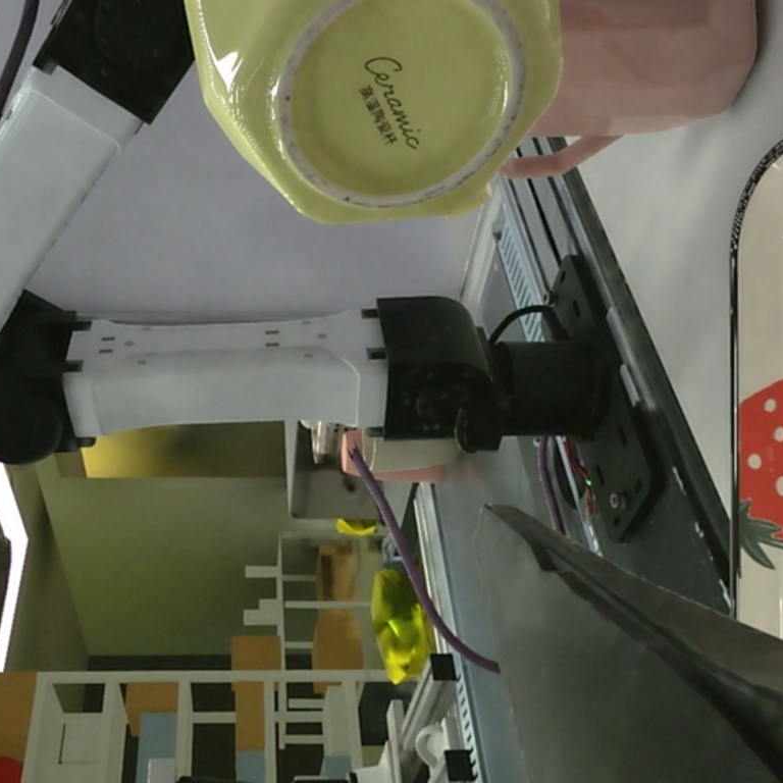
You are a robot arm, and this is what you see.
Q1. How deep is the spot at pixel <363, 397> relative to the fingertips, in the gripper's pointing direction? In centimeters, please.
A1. 26.3 cm

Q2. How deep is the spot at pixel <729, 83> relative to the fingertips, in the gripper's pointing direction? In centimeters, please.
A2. 28.8 cm

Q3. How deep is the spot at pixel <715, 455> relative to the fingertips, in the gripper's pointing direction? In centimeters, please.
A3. 17.8 cm

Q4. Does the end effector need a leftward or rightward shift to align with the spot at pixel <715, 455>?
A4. right

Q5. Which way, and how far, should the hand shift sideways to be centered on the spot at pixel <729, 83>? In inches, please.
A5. 9.0 in right

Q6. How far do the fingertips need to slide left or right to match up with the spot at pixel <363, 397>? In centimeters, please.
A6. 7.1 cm right

